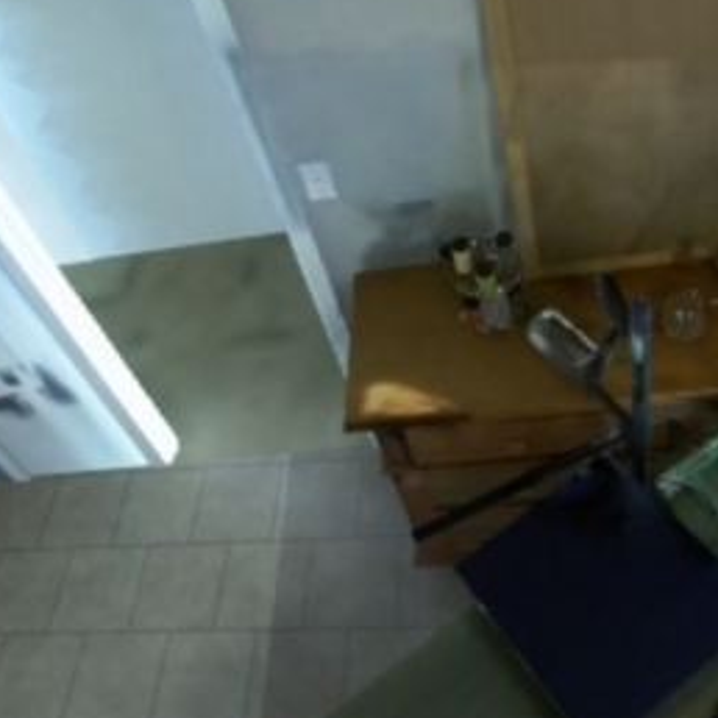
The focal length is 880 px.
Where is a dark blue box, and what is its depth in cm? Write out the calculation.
Position in the image: (630, 649)
Edge pixels: (526, 667), (696, 537)
Size in pixels = sqrt((696 - 526)^2 + (667 - 537)^2) = 214 px
Real size ≈ 39.5 cm
Distance from the camera = focal length * real size / size in pixels = 880 * 39.5 / 214 = 162.4 cm
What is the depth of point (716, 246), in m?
2.134
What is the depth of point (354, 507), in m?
2.910
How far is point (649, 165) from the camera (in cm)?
199.4
